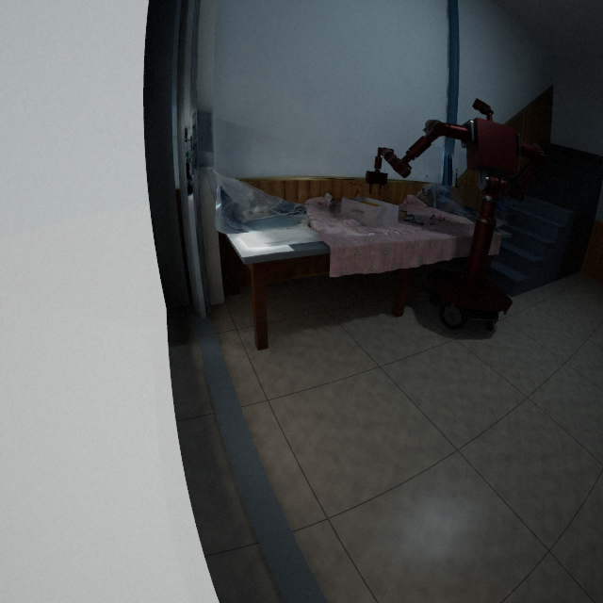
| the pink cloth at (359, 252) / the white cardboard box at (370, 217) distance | 39.6cm |
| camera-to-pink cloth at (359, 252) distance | 149.9cm |
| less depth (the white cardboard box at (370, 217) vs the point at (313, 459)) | the point at (313, 459) |
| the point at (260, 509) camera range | 83.2cm |
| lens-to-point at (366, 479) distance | 95.8cm |
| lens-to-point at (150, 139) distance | 144.5cm |
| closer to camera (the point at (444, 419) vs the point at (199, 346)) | the point at (444, 419) |
